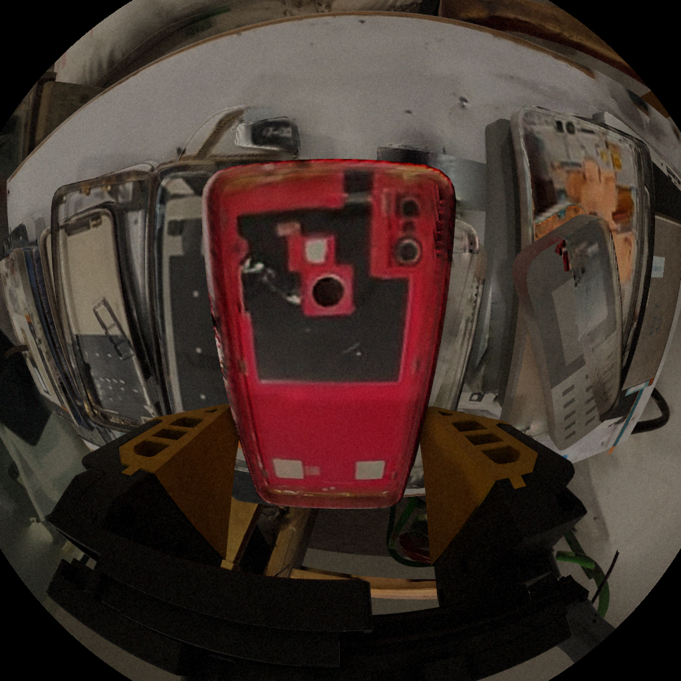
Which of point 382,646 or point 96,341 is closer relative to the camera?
point 382,646

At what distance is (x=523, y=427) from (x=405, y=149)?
136mm

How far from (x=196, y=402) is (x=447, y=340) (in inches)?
5.04

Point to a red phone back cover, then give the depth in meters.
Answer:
(310, 344), 0.096 meters

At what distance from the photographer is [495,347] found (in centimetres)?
11.8

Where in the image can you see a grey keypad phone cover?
(578, 374)

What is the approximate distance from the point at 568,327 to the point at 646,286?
3.33 inches

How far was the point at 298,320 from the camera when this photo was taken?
93 mm

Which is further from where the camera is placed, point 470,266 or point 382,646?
point 470,266

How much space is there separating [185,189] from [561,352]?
0.161m

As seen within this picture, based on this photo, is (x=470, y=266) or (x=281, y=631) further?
(x=470, y=266)

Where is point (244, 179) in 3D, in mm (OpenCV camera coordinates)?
(-30, -51, 73)

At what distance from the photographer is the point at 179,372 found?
0.125 metres

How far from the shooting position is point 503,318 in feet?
0.365

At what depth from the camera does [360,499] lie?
0.134 m

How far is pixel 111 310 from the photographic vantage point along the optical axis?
0.114 m

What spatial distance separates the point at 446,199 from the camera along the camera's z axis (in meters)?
0.072

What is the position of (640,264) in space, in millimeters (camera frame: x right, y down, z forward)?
(137, -35, 67)

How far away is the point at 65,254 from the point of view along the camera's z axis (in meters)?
0.099
